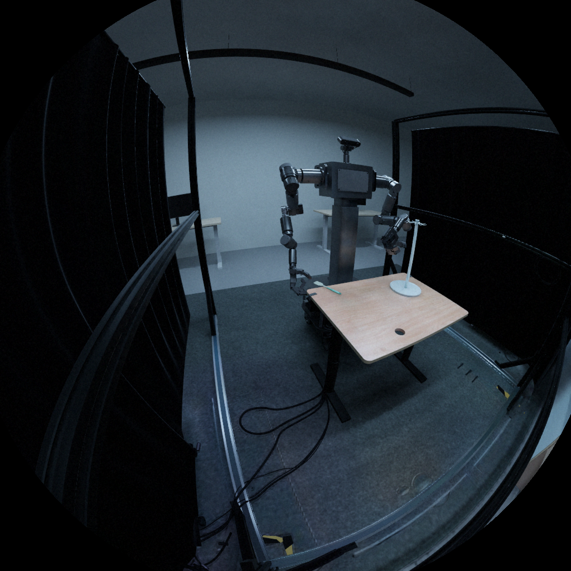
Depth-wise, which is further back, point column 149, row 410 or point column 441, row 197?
The farther one is point column 441, row 197.
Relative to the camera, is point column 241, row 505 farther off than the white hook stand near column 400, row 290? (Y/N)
N
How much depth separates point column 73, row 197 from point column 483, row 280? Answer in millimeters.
It's 1084 mm deeper.
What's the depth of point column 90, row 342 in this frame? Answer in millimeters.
About 172 mm.
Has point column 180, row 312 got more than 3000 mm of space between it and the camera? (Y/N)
N
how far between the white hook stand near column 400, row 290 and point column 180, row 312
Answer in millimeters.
It's about 1673 mm.
